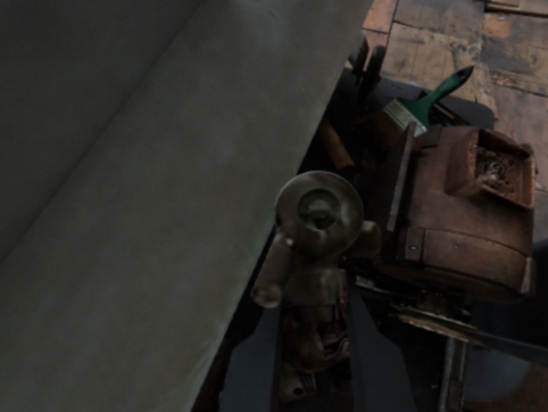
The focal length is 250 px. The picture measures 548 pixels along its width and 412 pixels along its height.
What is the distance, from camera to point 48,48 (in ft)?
0.295

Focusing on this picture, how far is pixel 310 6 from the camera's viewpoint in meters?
0.182

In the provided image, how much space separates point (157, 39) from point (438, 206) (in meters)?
0.277

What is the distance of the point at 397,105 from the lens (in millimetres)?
439

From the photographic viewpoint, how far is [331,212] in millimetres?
90

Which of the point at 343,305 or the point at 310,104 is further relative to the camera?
the point at 343,305

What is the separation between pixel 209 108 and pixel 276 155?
5.9cm

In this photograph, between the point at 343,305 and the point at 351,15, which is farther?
the point at 343,305

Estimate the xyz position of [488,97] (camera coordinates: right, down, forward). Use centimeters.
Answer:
(120.3, -60.6, 120.6)

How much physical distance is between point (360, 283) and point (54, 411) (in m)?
0.358

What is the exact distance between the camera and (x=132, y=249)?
0.123m

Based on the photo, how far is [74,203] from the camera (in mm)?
112

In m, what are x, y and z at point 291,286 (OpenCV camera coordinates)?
(0.008, 0.029, 0.091)

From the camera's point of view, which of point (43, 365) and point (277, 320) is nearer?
point (277, 320)

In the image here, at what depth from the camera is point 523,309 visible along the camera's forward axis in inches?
14.55

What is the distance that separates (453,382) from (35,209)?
47.6cm

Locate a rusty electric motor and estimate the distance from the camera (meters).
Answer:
(442, 240), 0.235 meters

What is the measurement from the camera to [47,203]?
10.8cm
